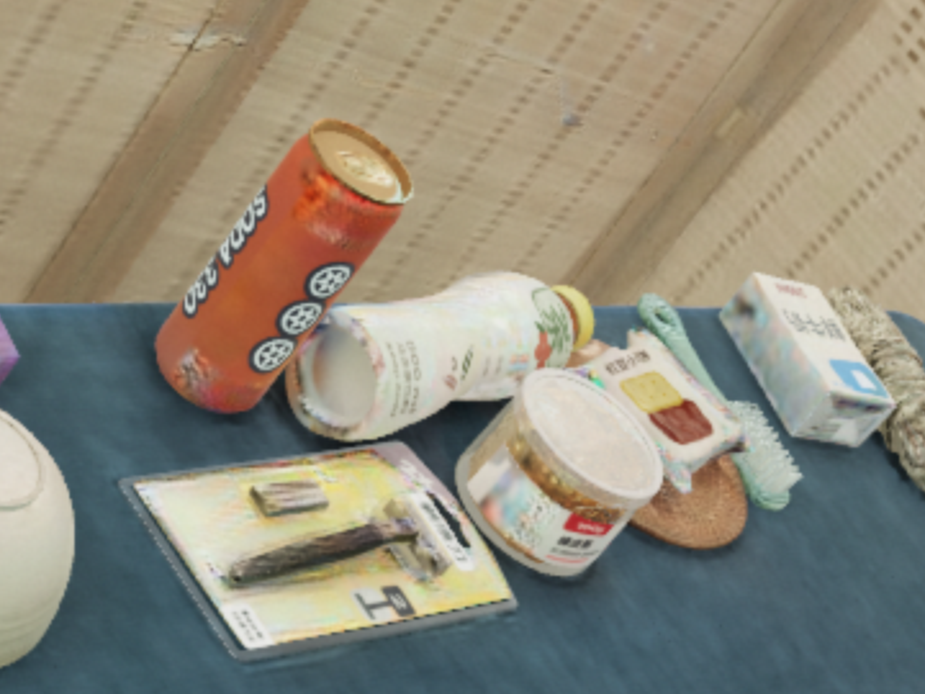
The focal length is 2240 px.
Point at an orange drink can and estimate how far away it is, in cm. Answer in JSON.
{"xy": [307, 217], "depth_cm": 99.1}
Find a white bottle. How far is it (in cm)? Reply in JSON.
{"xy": [409, 343], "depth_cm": 108.2}
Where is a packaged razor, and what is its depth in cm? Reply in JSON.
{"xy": [322, 535], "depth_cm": 99.5}
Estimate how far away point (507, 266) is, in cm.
211.4
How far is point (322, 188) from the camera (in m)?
0.986
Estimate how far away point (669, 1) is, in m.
1.949
